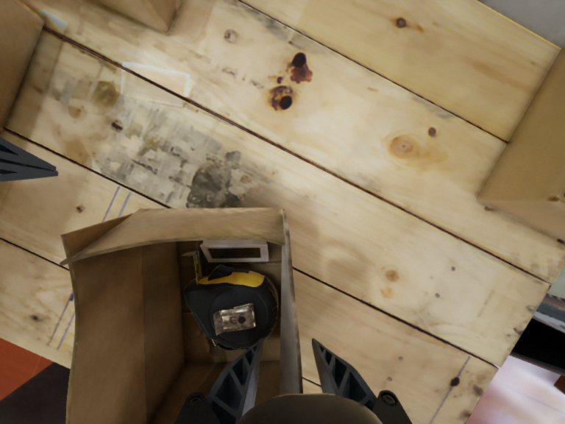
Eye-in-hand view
On which side, left or right, of the fingers is the surface at (560, 21)?
Right
Which way, and how far, should the hand shift sideways to be centered on the surface at (171, 399)?
Left 4.2 in
What depth does the camera see the surface at (171, 399) at?
7.3 in
How much approach distance remains between the fingertips and the surface at (560, 21)?
2.6 in
